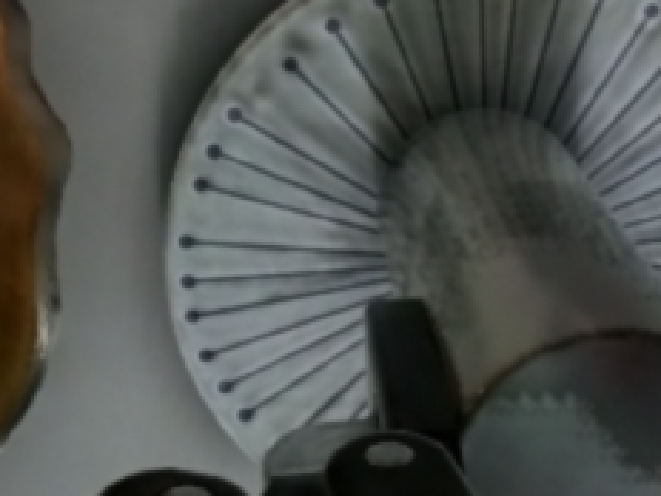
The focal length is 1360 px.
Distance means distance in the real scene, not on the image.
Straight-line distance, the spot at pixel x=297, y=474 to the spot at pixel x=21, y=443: 0.11 metres.
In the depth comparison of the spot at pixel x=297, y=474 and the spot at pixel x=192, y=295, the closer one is the spot at pixel x=297, y=474.
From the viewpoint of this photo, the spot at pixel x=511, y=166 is 0.18 metres away.
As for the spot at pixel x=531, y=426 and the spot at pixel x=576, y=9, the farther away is the spot at pixel x=576, y=9.
